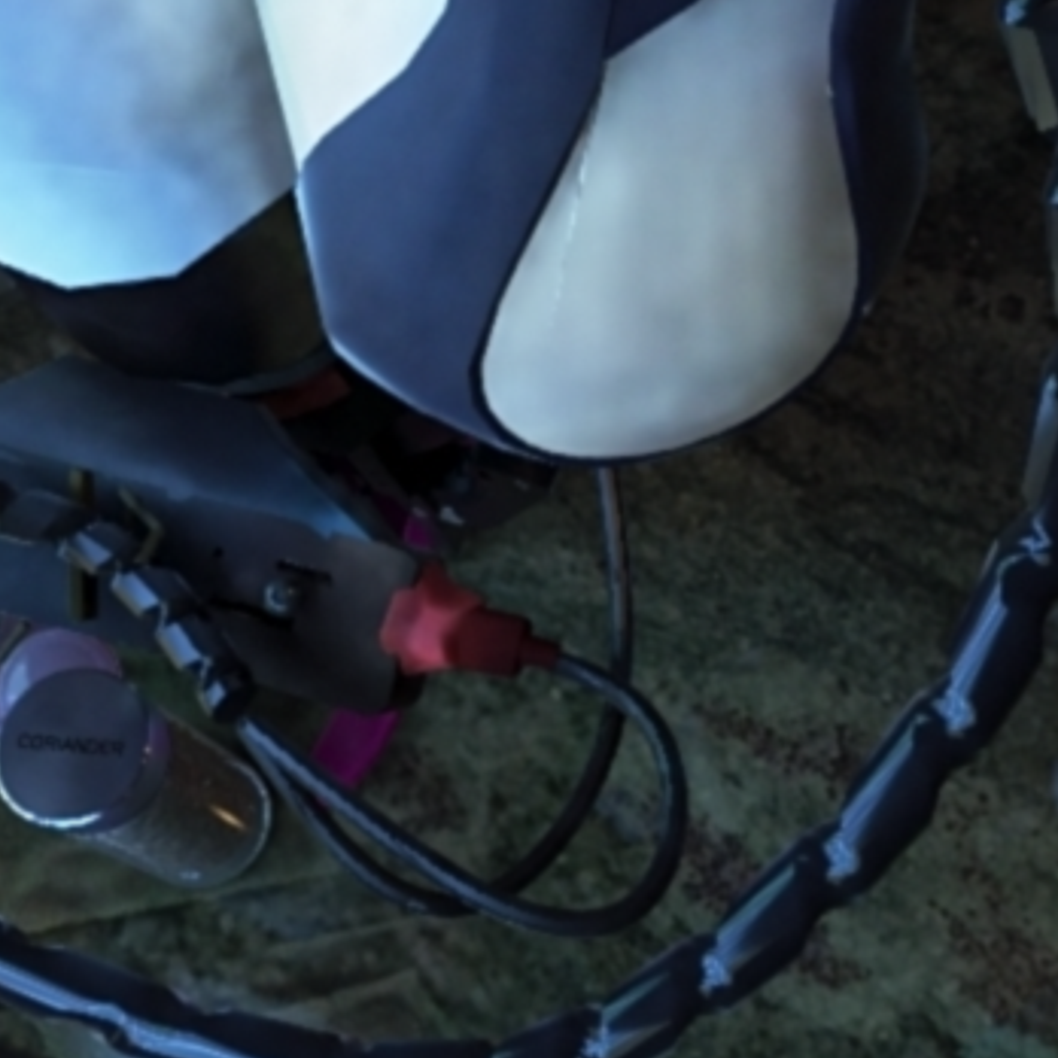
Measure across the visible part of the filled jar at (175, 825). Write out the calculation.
Physical size ≈ 4.1 cm
Edge pixels: (148, 872), (222, 748)
Apparent size = √((222 − 148)² + (872 − 748)²) = 144 px
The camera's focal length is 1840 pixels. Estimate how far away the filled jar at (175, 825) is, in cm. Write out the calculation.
Depth = focal length × physical size / apparent size = 1840 × 4.1 / 144 = 52.4 cm
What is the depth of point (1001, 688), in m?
0.236
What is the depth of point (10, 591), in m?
0.404
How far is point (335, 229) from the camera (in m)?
0.270
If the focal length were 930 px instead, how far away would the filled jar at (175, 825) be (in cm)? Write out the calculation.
Depth = focal length × physical size / apparent size = 930 × 4.1 / 144 = 26.5 cm
